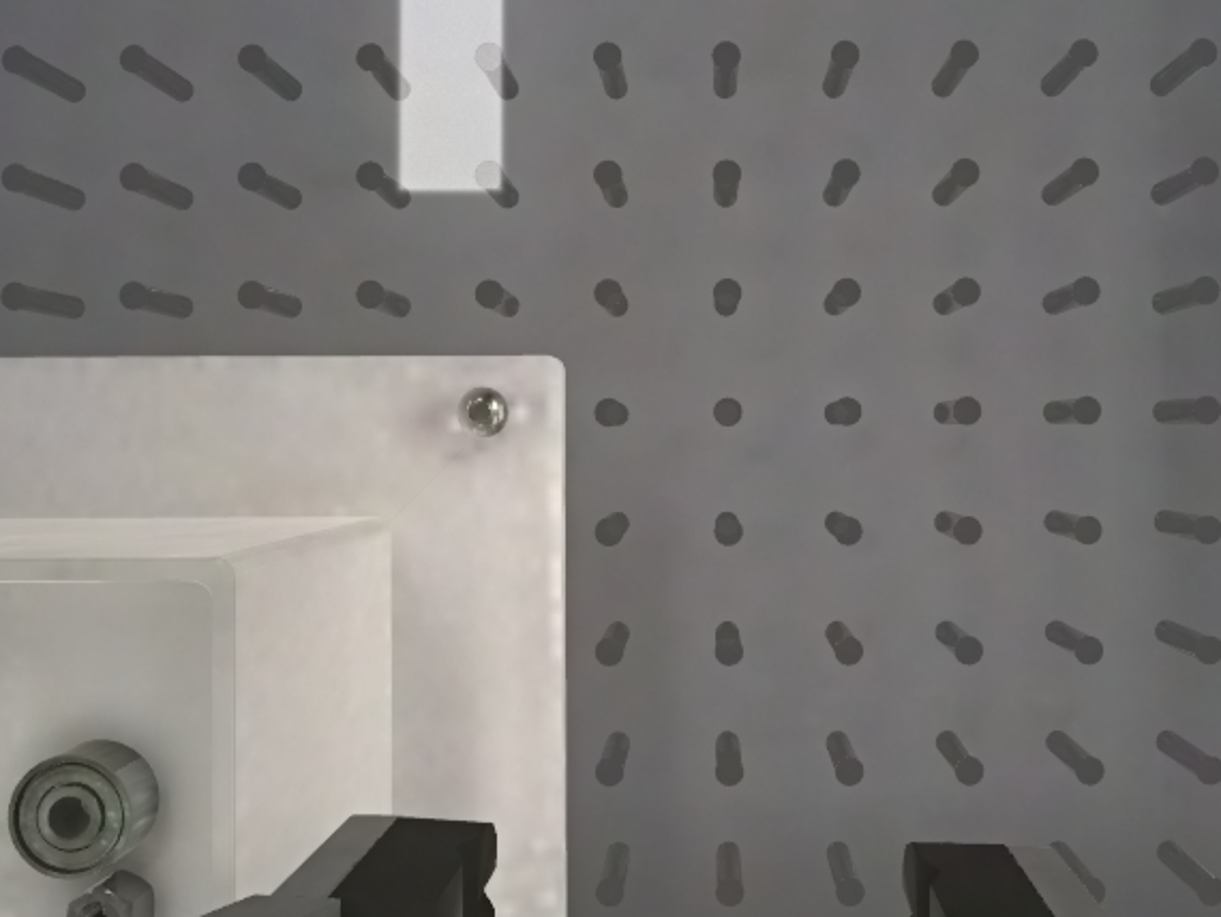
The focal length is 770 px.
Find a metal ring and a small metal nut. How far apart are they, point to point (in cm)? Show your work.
Metal ring: at (56, 795), depth ≈ 14.8 cm
Small metal nut: at (114, 892), depth ≈ 15.0 cm
Difference in the image plane ≈ 2.2 cm
Depth difference = 15.0 - 14.8 = 0.2 cm
Distance = √(difference in the image plane² + depth difference²) = √(2.2² + 0.2²) = 2.2 cm
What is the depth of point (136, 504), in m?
0.158
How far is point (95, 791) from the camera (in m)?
0.149
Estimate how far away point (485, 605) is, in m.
0.157
